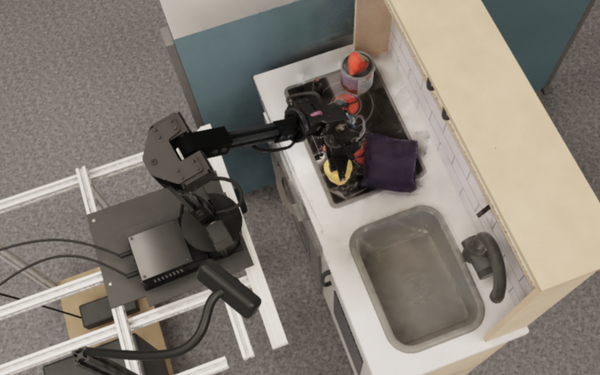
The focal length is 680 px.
Prompt: How far is the purple cloth at (396, 161) from where the picture was taken?
Response: around 4.2 feet

Prompt: depth from camera for the surface at (6, 329)
Response: around 6.0 feet

Prompt: How far do you reckon the surface at (59, 246) is from the purple cloth at (396, 161)?
Response: around 3.6 feet

Prompt: Give me the depth of the surface at (201, 103).
Response: around 4.8 feet

